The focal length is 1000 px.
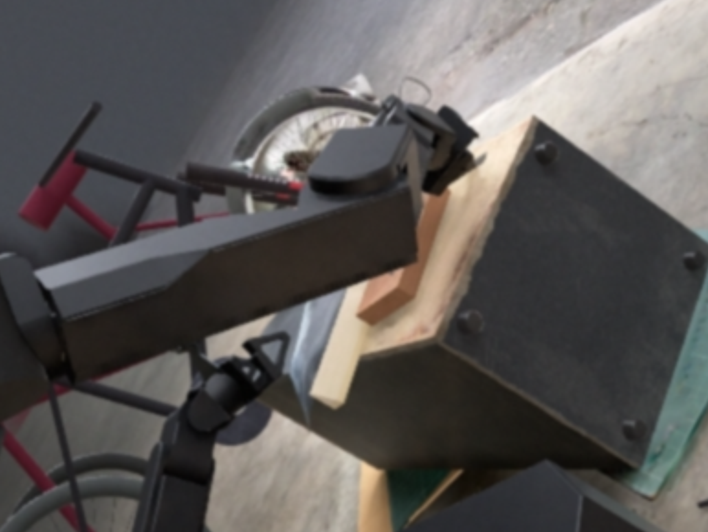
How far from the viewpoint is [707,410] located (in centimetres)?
121.5

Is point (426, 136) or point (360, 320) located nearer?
point (426, 136)

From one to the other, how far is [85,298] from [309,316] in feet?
2.968

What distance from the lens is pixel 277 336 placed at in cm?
141.6

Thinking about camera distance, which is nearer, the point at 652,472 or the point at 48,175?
the point at 652,472

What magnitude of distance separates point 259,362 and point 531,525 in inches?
20.06

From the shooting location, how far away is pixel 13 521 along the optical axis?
2130mm

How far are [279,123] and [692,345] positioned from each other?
132.8 centimetres

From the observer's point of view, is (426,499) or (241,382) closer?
(241,382)

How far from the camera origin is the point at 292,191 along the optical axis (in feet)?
7.564

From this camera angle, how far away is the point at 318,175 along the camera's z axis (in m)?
0.887

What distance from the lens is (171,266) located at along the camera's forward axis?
80.5 cm

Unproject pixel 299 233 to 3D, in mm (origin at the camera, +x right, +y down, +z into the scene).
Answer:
(-46, -27, 847)

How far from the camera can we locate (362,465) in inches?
80.88

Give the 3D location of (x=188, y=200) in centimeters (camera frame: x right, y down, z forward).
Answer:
(-37.5, -14.8, 226.6)

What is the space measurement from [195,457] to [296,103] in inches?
50.18

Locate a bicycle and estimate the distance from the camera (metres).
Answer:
(235,191), 2.314 metres

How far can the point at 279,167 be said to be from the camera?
104.13 inches
